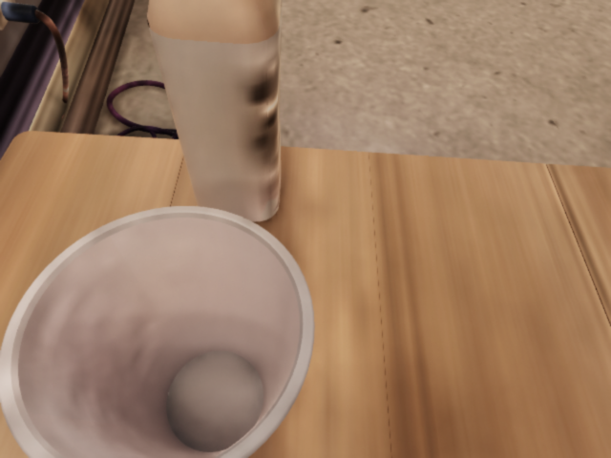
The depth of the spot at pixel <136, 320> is 19.1 centimeters.
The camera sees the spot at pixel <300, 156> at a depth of 35.3 centimeters.
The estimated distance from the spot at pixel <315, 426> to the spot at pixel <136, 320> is 12.0 centimeters.
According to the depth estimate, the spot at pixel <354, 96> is 110.2 centimeters from the camera.
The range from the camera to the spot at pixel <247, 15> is 18.1 centimeters.
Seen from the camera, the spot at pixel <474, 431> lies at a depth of 23.9 centimeters.
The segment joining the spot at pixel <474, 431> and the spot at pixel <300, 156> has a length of 23.8 centimeters.
